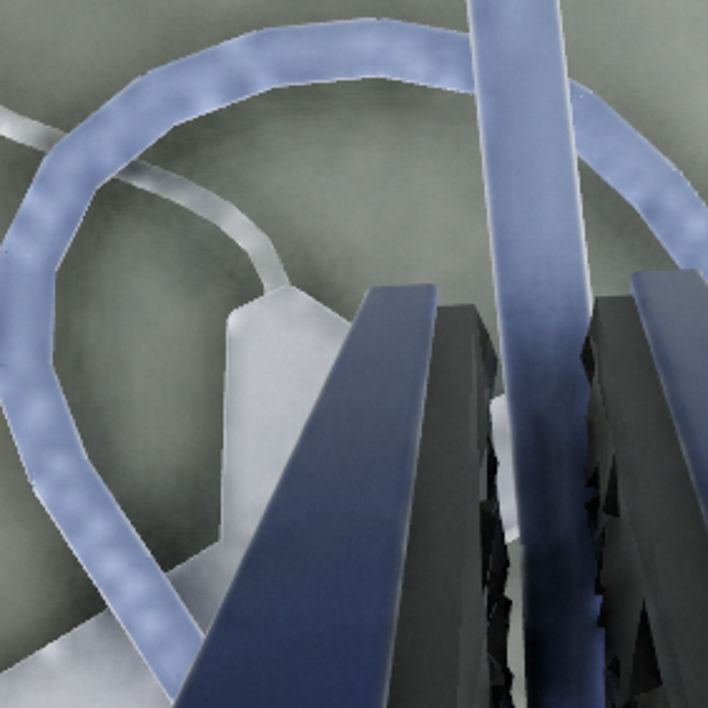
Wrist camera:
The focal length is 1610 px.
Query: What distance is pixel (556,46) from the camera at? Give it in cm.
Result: It's 9 centimetres away.
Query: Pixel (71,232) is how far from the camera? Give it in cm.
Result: Roughly 15 centimetres.
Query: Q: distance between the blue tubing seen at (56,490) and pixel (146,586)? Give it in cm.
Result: approx 1 centimetre
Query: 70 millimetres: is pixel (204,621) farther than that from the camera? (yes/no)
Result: Yes
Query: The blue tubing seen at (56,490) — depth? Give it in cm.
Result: That's 14 centimetres.
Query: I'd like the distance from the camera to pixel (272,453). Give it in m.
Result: Depth: 0.15 metres.
